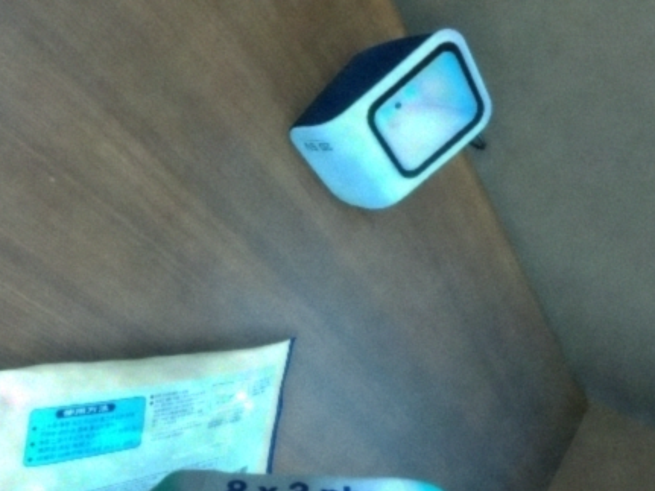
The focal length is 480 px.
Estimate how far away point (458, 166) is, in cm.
49.9
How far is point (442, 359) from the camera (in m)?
0.554
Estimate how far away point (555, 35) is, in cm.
33.6
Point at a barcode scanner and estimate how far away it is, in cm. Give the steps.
Pixel: (373, 157)
Endpoints: (319, 177), (468, 50)
Span in pixels = sqrt((468 - 319)**2 + (177 - 50)**2) = 196 px
Real span ~ 13.6 cm
Depth = focal length * real span / span in pixels = 480 * 13.6 / 196 = 33.3 cm
